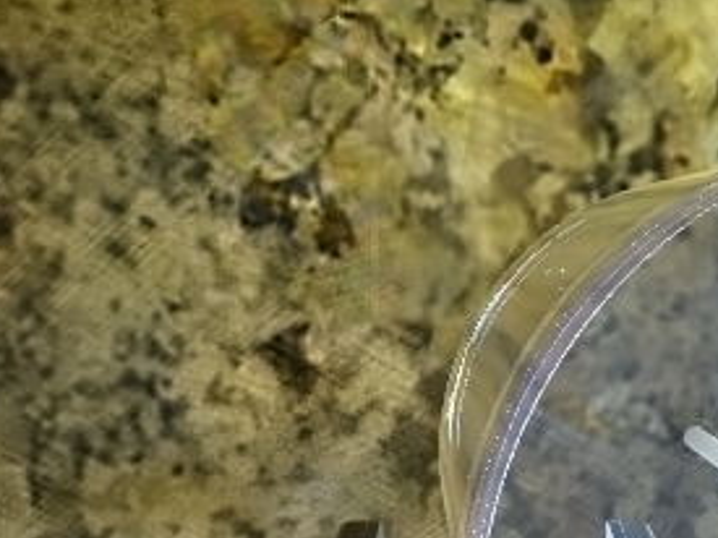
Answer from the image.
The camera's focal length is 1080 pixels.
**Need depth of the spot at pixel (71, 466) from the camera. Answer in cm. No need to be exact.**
about 24 centimeters

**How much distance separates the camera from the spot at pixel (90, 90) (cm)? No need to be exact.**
about 24 centimeters

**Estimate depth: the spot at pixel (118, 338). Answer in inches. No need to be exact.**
about 9 inches

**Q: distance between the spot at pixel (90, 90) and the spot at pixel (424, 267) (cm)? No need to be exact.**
about 8 centimeters

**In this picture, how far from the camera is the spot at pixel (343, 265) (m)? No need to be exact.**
about 0.24 meters

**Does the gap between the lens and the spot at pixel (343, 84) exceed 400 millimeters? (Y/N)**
N

